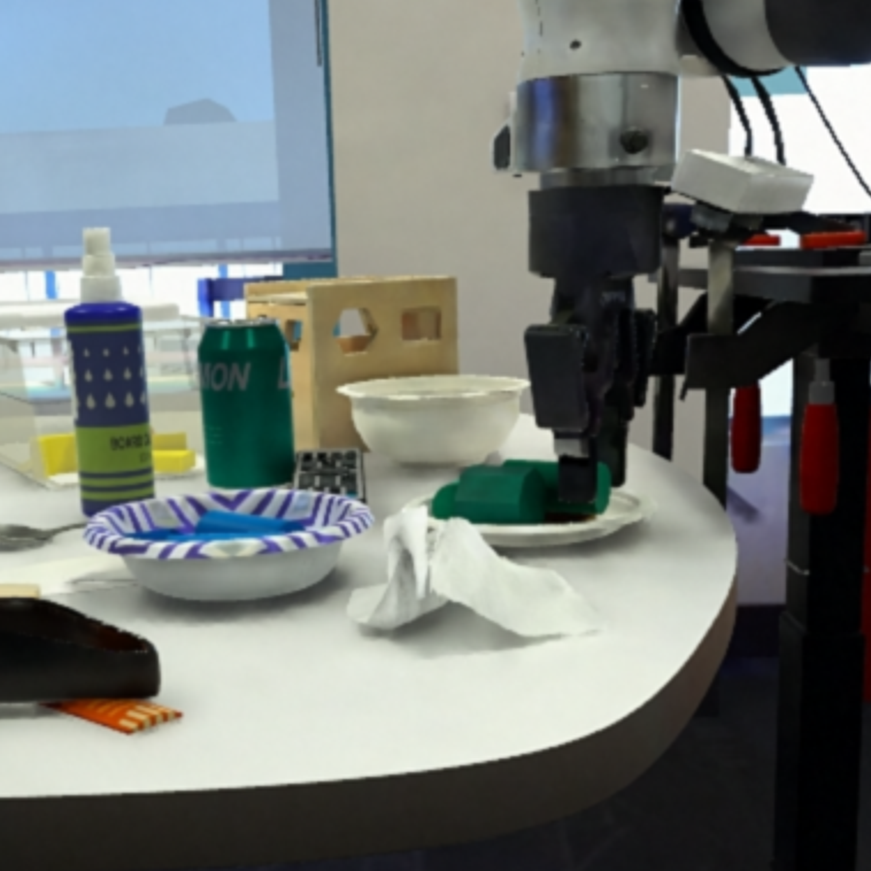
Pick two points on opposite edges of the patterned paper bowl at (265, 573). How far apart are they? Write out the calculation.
Real span ≈ 12.6 cm
Edges: (91, 544), (342, 544)
Span in pixels = 342 − 91 = 251 px
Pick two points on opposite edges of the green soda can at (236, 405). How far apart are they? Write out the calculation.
Real span ≈ 6.3 cm
Edges: (202, 407), (291, 402)
Span in pixels = √((291 − 202)² + (407 − 402)²) = 89 px
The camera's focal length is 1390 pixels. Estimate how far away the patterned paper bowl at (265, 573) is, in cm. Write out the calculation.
Depth = focal length × real span ÷ span in pixels = 1390 × 12.6 ÷ 251 = 69.8 cm
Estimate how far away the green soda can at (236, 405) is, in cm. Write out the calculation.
Depth = focal length × real span ÷ span in pixels = 1390 × 6.3 ÷ 89 = 98.4 cm
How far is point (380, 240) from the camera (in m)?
2.505
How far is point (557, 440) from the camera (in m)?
0.771
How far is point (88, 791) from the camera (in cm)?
46.4
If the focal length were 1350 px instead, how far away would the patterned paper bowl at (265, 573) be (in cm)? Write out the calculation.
Depth = focal length × real span ÷ span in pixels = 1350 × 12.6 ÷ 251 = 67.8 cm
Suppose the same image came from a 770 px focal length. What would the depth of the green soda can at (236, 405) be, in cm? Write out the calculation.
Depth = focal length × real span ÷ span in pixels = 770 × 6.3 ÷ 89 = 54.5 cm
